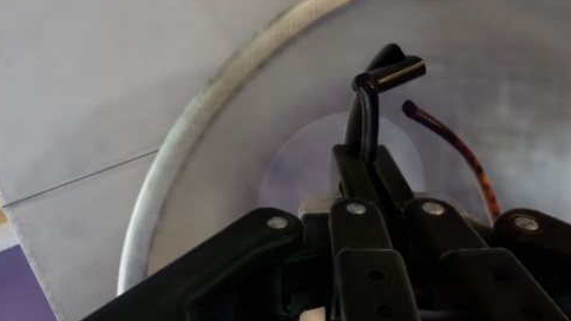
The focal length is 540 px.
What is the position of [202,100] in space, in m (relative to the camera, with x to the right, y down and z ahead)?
(-0.020, -0.015, 0.131)

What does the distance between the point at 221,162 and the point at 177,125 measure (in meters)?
0.073

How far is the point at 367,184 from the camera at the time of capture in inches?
5.51

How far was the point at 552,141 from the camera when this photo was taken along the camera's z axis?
0.740 feet

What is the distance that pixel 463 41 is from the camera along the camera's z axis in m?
0.205

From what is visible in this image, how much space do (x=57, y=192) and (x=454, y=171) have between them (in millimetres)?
170

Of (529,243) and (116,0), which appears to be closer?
(529,243)

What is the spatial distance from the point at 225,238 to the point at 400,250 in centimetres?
4.2

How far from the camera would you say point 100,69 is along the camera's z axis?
0.631 feet

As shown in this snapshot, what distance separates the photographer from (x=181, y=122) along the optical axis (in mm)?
131

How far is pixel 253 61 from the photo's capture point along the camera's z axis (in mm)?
133

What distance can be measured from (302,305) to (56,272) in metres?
0.127

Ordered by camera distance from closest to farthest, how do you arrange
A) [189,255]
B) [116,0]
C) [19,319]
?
[189,255]
[116,0]
[19,319]

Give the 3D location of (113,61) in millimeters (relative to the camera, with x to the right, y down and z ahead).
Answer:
(-62, -36, 193)

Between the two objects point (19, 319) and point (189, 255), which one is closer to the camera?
point (189, 255)

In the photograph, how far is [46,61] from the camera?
18.6cm

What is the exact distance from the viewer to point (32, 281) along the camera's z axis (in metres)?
0.715

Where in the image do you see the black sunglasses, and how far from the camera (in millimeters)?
(367, 113), 148 millimeters
